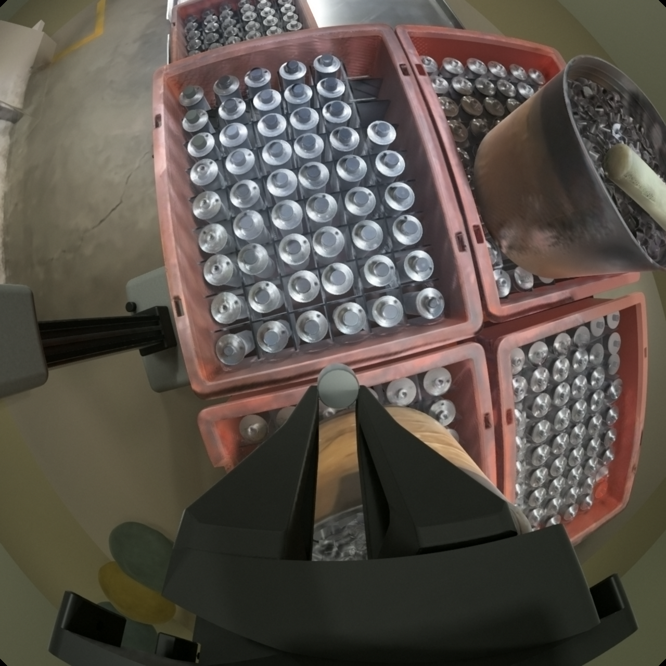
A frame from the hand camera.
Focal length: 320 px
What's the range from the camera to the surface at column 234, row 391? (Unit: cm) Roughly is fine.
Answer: 29 cm
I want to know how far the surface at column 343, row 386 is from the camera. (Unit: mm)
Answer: 111 mm
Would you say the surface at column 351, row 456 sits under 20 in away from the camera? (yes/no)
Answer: yes
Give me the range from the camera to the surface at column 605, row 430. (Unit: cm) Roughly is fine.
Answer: 37 cm
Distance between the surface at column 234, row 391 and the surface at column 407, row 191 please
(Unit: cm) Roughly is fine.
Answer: 27 cm
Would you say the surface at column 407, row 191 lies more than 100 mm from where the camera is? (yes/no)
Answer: yes
